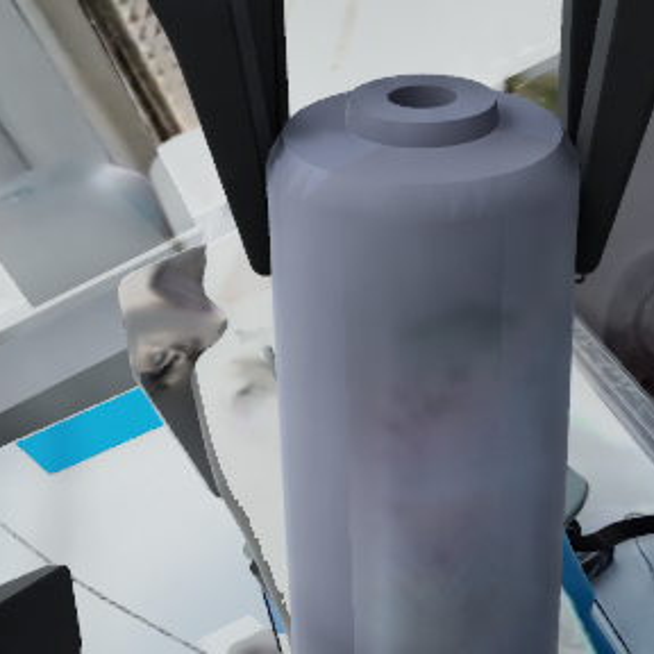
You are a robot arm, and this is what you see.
Prompt: Looking down from my wrist, is the point at (230, 346) off to my left? Return JSON.
Response: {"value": true}

Prompt: How far must the end effector travel sideways and vertically to aim directly at the point at (443, 144)? (Unit: cm) Return JSON. Count right and up as positive.
Response: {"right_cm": 0.5, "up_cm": 6.0}

Prompt: how far do I still have to push forward to be even with the point at (398, 600)
(Unit: cm) Return JSON.
Response: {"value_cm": 1.0}

